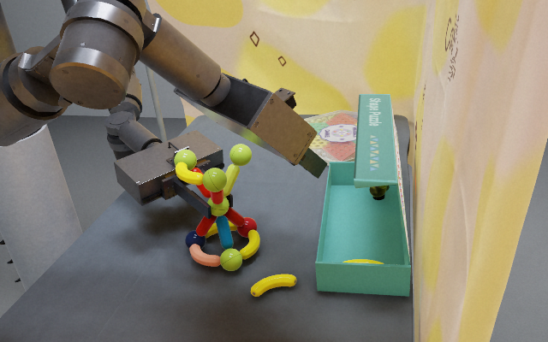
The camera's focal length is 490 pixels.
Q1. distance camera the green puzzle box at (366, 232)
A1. ~82.1 cm

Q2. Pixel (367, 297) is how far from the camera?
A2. ~68.7 cm

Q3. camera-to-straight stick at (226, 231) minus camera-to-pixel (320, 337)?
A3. ~12.7 cm

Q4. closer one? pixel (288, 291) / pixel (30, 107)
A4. Pixel (30, 107)

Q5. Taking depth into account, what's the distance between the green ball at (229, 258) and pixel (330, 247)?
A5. ~16.5 cm

